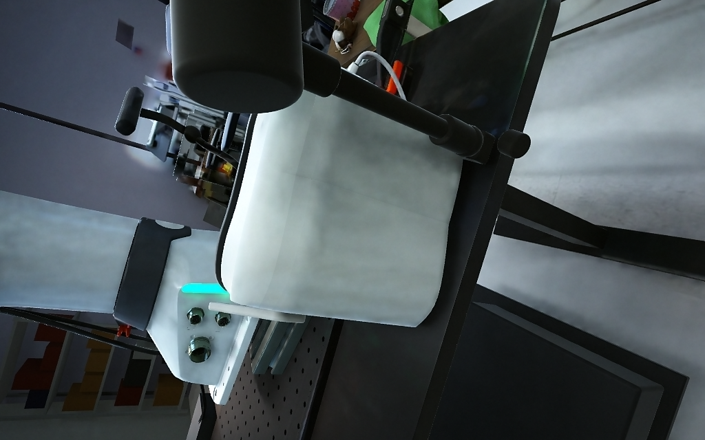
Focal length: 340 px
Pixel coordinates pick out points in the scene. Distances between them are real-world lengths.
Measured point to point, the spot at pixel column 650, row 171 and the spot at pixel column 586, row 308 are 36.5 centimetres apart.
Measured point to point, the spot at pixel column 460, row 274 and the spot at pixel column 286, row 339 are 25.2 centimetres apart.
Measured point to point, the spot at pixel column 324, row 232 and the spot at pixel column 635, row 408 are 65.1 centimetres apart.
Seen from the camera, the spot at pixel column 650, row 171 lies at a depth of 81.5 centimetres.
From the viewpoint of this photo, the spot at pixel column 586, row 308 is 86.2 centimetres away.
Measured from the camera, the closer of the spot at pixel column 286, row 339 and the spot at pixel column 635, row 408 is the spot at pixel column 286, row 339.
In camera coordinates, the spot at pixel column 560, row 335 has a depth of 74.8 centimetres.
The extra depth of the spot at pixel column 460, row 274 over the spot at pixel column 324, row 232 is 5.4 centimetres.
